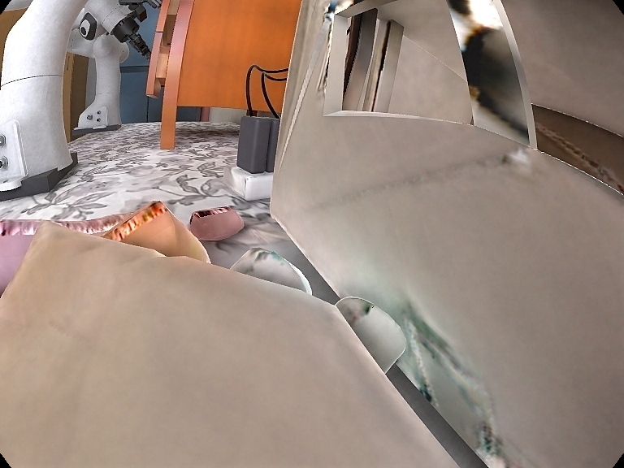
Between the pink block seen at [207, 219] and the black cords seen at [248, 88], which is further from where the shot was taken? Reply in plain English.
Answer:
Looks like the black cords.
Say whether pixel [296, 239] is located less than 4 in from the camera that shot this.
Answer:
No.
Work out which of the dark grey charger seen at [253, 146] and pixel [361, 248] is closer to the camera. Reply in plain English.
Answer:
It looks like pixel [361, 248] is nearer.
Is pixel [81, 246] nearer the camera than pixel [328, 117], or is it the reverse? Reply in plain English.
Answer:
Pixel [81, 246], by the look of it.
